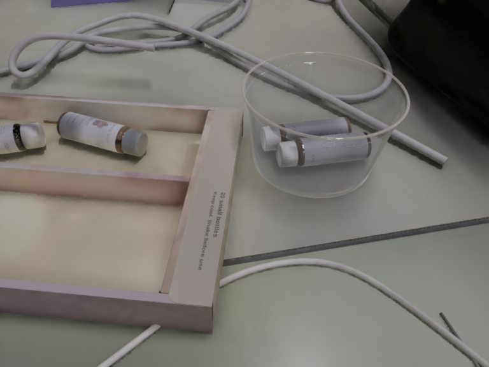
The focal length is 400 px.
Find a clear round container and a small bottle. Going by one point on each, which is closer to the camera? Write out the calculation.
Clear round container: at (286, 153), depth ≈ 28.9 cm
Small bottle: at (13, 137), depth ≈ 33.3 cm
Comparison: 28.9 < 33.3
Answer: clear round container
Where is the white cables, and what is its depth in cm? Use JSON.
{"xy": [119, 43], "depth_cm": 40.1}
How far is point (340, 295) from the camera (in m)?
0.262
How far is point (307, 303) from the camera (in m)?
0.257
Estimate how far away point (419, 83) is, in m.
0.450
